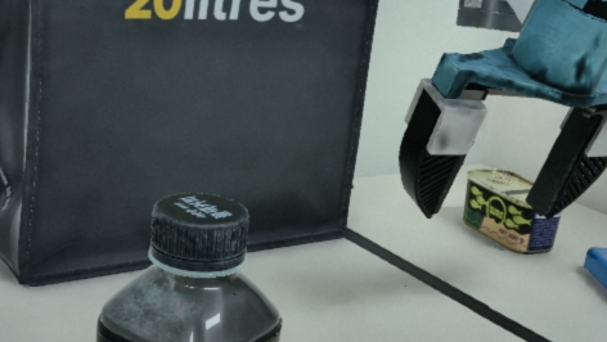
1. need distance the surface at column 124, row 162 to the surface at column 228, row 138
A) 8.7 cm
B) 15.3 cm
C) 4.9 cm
A) 8.7 cm
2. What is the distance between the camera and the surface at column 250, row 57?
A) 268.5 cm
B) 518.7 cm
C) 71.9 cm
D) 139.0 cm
C) 71.9 cm
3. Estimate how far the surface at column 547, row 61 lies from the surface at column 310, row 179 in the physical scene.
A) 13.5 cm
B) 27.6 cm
B) 27.6 cm
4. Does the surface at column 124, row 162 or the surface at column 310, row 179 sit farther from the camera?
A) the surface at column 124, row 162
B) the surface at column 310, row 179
B) the surface at column 310, row 179
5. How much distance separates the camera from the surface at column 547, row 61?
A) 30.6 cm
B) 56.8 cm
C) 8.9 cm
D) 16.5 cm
B) 56.8 cm
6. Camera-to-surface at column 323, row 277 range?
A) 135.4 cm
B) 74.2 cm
B) 74.2 cm
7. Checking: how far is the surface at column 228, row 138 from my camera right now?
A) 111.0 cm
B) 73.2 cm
B) 73.2 cm
